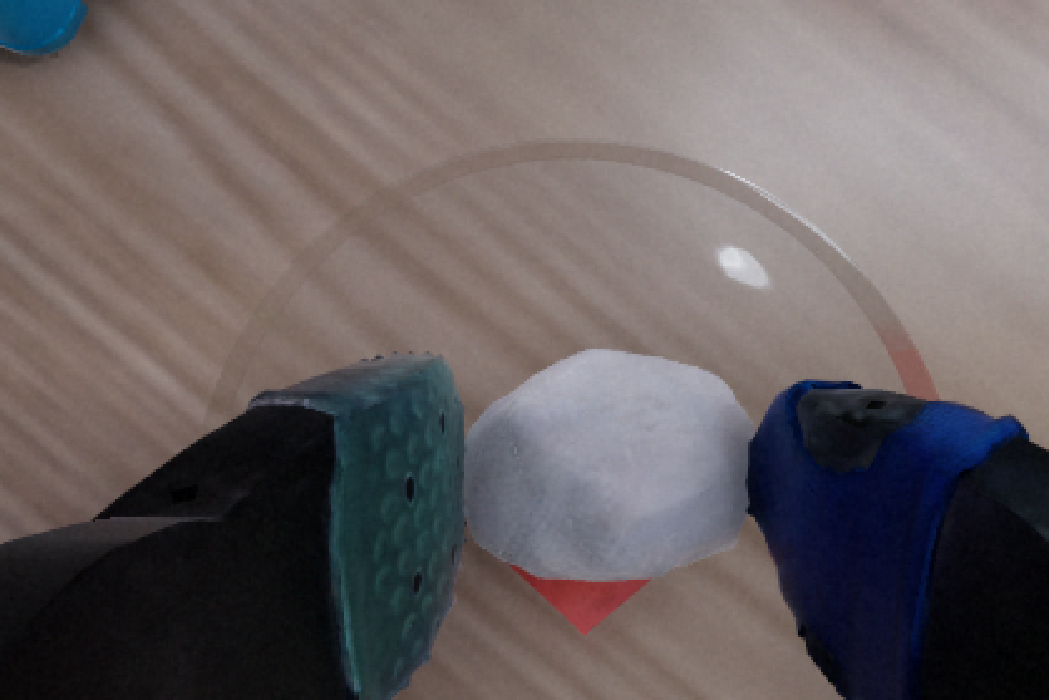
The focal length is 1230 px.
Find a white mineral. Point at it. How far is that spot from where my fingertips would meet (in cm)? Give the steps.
Where the fingertips would meet: at (606, 396), depth ≈ 12.5 cm
White mineral: at (646, 493), depth ≈ 10.9 cm
Ahead = object depth − fingertip depth = 10.9 − 12.5 = -1.6 cm
Right of the fingertips ≈ 0.3 cm
Down from the fingertips ≈ 0.6 cm
Straight-line distance = √(ahead² + right² + down²) = √((-1.6)² + 0.3² + 0.6²) = 1.7 cm
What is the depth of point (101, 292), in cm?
16.6
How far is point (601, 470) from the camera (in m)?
0.11
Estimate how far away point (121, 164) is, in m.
0.17
